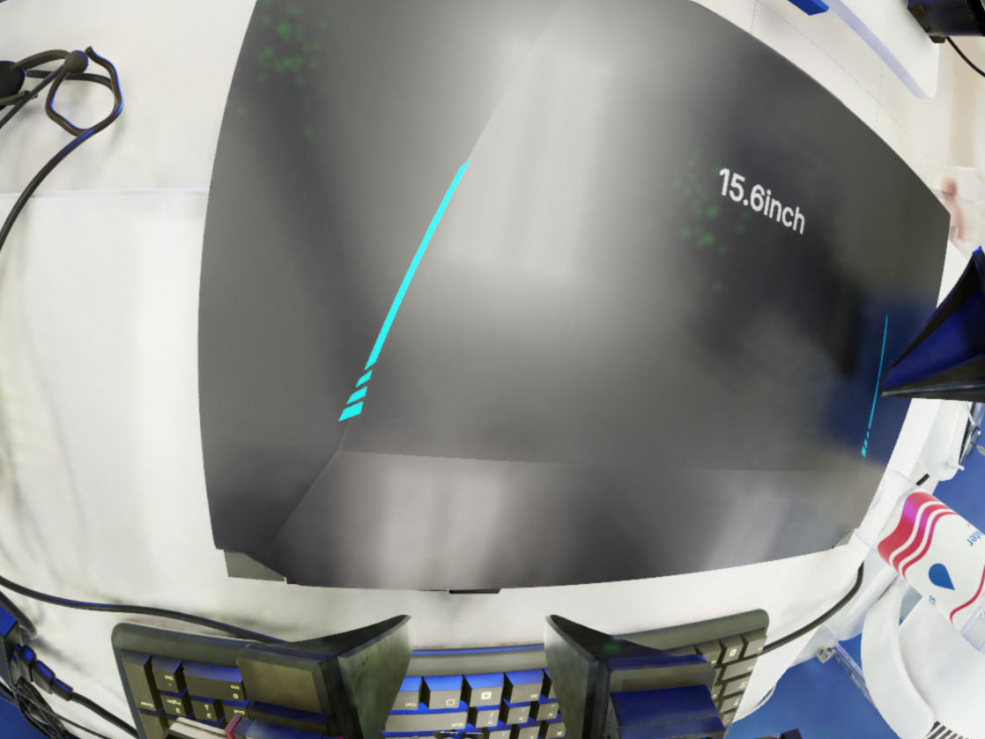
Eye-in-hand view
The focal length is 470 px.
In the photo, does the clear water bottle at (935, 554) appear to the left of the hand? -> no
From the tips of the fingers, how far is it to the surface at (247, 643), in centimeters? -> 13.1
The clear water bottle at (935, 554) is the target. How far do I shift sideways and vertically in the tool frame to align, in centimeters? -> 29.8 to the right; 1.6 down
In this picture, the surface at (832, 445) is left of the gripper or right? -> right
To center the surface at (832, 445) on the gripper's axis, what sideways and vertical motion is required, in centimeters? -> 17.5 to the right; 6.2 up
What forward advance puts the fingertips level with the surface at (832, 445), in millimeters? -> 36
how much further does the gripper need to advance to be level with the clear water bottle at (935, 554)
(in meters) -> 0.042
